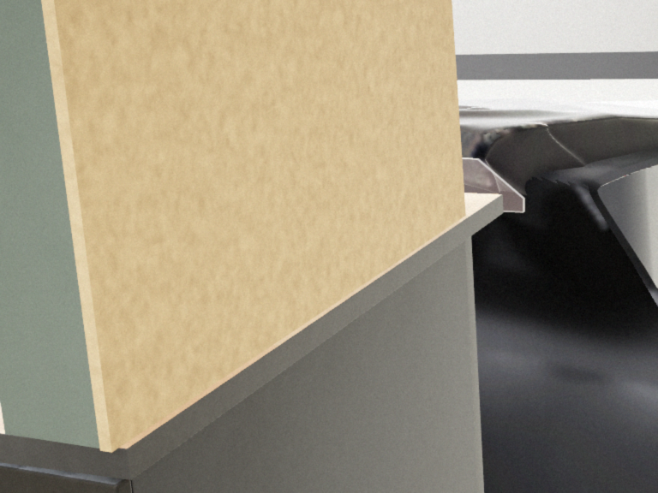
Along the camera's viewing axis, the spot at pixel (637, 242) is 113.7 cm out.
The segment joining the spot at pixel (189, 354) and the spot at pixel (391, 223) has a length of 18.5 cm.
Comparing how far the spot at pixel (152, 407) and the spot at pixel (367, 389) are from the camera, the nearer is the spot at pixel (152, 407).
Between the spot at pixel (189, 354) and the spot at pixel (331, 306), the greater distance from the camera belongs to the spot at pixel (331, 306).
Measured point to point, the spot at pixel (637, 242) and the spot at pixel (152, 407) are 75.2 cm apart.
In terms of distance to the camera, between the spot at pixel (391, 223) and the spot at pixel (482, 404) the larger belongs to the spot at pixel (482, 404).
